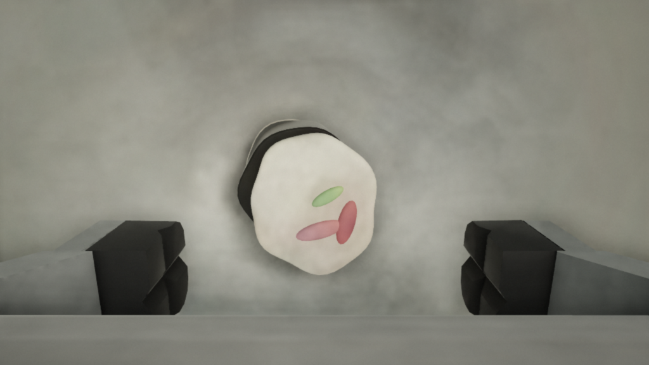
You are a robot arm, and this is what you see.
- nearest to cam (the spot at pixel (638, 285)|the spot at pixel (220, 19)): spot at pixel (638, 285)
- nearest to cam (the spot at pixel (400, 282)|the spot at pixel (56, 246)): spot at pixel (56, 246)
- distance the spot at pixel (638, 285) to the spot at pixel (56, 246) (centimetres): 11
